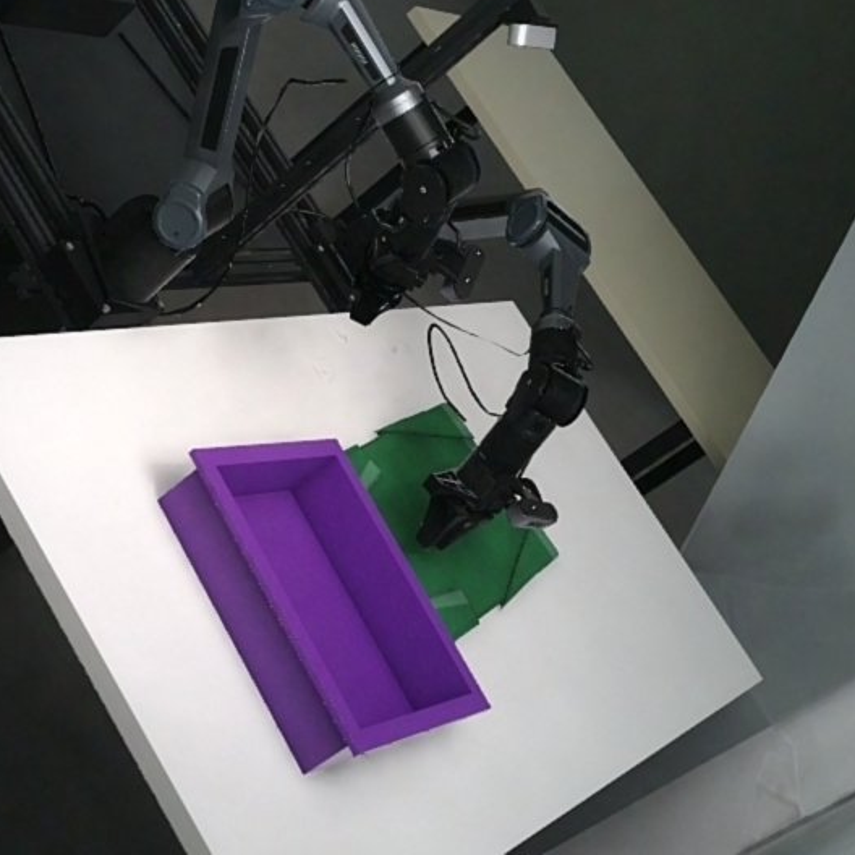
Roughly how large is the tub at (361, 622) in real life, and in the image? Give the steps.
Actual size ≈ 34.9 cm
Opposite edges: (239, 445), (398, 743)
Apparent size = √((398 - 239)² + (743 - 445)²) = 338 px
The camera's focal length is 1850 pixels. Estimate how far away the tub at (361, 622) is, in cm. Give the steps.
Distance from the camera = focal length · actual size / apparent size = 1850 · 34.9 / 338 = 191.0 cm
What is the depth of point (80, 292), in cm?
203.2
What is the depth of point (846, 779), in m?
2.761
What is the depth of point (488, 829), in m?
2.004
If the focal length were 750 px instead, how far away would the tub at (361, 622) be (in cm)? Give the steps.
Distance from the camera = focal length · actual size / apparent size = 750 · 34.9 / 338 = 77.4 cm
